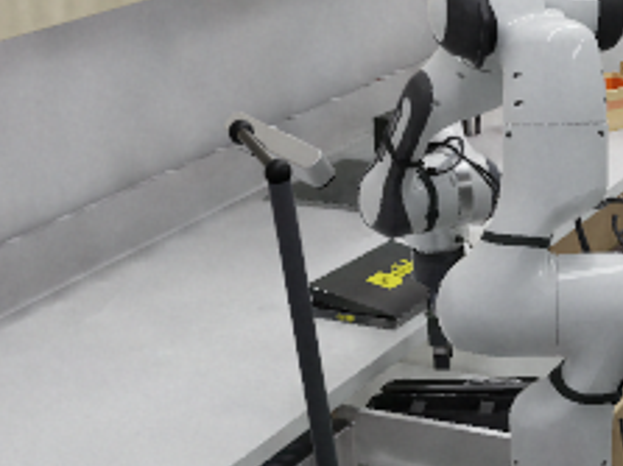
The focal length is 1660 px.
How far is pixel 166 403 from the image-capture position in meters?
2.183

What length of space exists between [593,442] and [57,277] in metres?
1.162

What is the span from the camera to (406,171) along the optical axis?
6.674 feet

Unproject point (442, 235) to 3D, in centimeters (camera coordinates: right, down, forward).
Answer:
(17.5, 0.4, 220.2)

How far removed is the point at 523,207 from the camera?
5.568 ft

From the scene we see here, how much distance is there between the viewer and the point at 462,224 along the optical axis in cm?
212.6

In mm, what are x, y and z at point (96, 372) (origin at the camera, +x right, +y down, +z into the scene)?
(-295, 193, 2302)

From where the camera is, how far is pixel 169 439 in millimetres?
2071

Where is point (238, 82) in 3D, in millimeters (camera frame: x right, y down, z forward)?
(-133, -278, 3084)

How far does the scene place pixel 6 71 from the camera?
253.1 centimetres

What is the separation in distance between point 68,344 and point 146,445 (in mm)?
396

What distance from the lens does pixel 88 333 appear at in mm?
2453

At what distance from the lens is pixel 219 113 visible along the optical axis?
3.038m

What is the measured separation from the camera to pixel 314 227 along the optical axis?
2.891m
